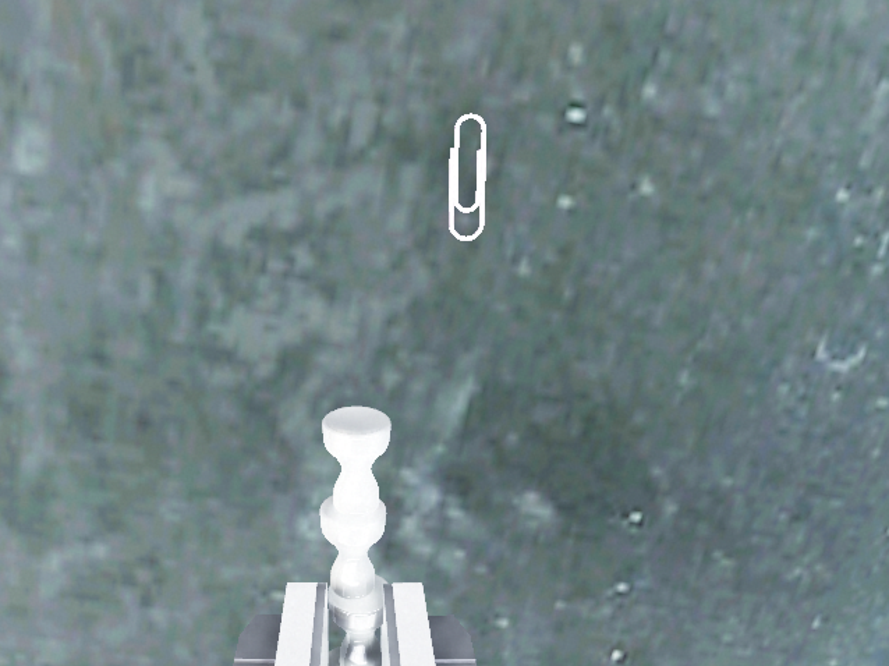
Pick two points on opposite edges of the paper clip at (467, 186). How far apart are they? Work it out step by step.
Physical size ≈ 2.7 cm
Opposite edges: (466, 240), (469, 114)
Apparent size = sqrt((469 - 466)^2 + (240 - 114)^2) = 126 px
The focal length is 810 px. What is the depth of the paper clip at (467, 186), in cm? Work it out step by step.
Distance from the camera = focal length * physical size / apparent size = 810 * 2.7 / 126 = 17.4 cm
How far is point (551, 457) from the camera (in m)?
0.195
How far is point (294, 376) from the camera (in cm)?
18.8
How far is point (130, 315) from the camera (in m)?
0.182
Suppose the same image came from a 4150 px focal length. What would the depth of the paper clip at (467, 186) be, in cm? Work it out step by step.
Distance from the camera = focal length * physical size / apparent size = 4150 * 2.7 / 126 = 88.9 cm
